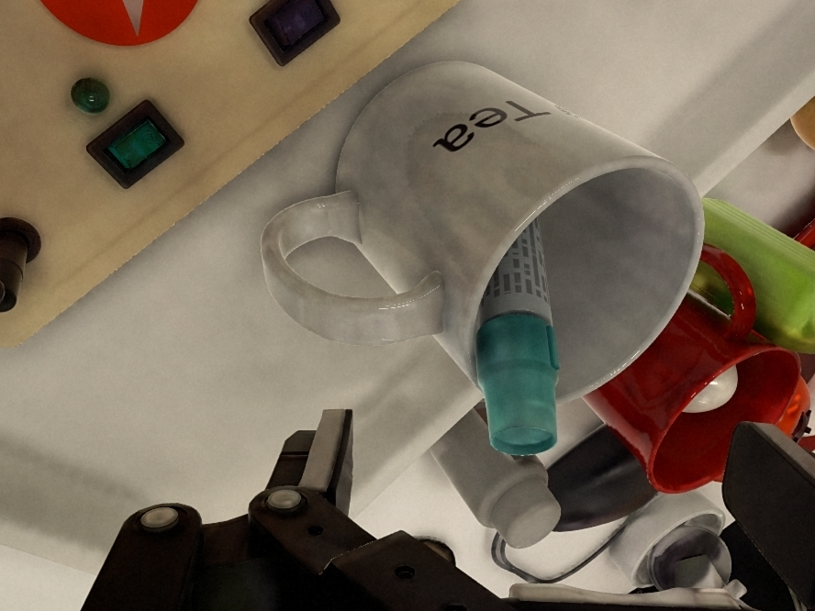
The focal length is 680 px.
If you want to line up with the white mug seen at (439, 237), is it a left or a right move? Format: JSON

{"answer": "left"}

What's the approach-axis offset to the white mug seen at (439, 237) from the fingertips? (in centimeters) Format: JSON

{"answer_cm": 3.5}

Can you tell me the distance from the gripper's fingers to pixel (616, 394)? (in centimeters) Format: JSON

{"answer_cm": 17.3}

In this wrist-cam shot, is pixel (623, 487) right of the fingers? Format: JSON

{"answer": true}

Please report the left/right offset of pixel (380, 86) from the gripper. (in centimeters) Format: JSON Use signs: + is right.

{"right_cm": -4.1}

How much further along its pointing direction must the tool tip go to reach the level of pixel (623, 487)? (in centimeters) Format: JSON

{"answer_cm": 20.9}

